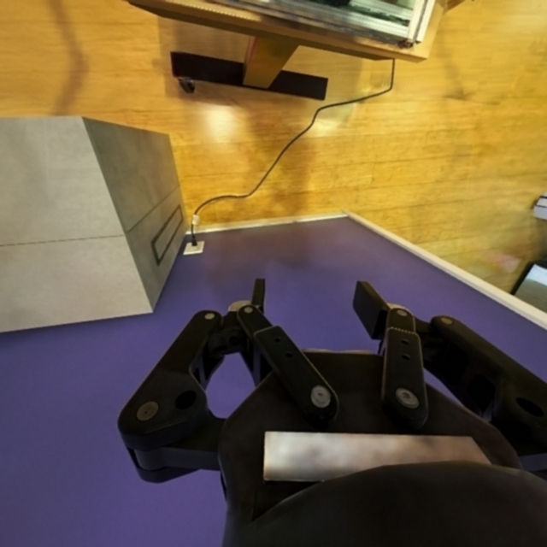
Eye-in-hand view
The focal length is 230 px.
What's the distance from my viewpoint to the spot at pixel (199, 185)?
1176 mm
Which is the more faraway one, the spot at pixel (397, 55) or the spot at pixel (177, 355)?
The spot at pixel (397, 55)
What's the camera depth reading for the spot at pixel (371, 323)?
136 mm
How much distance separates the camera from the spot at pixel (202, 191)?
1192 mm
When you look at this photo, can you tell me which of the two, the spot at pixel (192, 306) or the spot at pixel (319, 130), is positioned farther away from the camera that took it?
The spot at pixel (319, 130)
